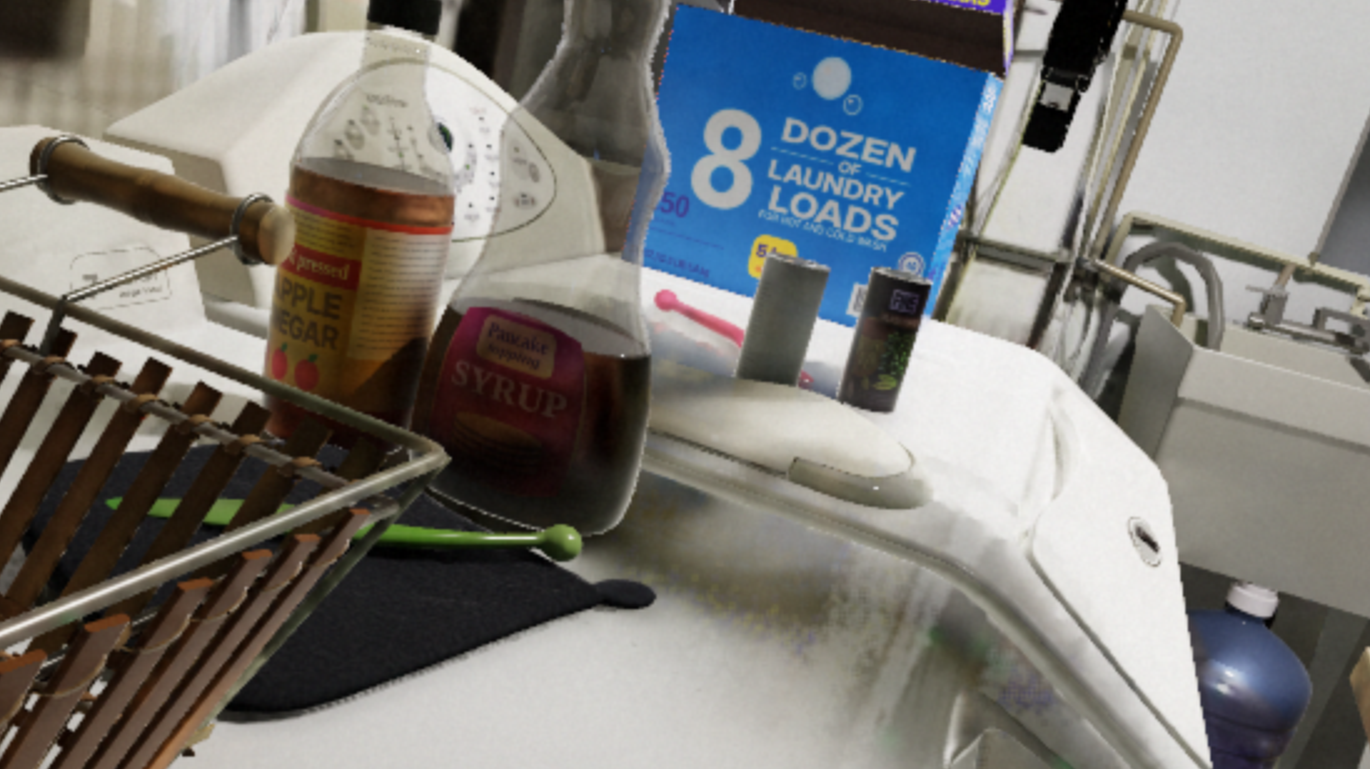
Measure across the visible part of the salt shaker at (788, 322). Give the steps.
Physical span ≈ 4.0 cm
Opposite edges: (751, 312), (813, 329)
Apparent span = √((813 − 751)² + (329 − 312)²) = 64 px
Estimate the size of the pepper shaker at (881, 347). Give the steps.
Physical span ≈ 9.7 cm
Opposite edges: (864, 409), (903, 271)
Apparent span = √((903 − 864)² + (409 − 271)²) = 143 px
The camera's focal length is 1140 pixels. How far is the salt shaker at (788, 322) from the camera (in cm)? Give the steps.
Distance = focal length × physical span / apparent span = 1140 × 4.0 / 64 = 71.2 cm
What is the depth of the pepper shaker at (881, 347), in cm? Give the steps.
Distance = focal length × physical span / apparent span = 1140 × 9.7 / 143 = 77.3 cm
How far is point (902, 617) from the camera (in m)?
0.46
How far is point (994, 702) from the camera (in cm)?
44.5
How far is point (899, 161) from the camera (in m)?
0.98
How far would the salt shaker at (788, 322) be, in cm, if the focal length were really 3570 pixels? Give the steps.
Distance = focal length × physical span / apparent span = 3570 × 4.0 / 64 = 223.1 cm
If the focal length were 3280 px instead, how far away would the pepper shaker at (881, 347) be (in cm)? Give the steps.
Distance = focal length × physical span / apparent span = 3280 × 9.7 / 143 = 222.5 cm
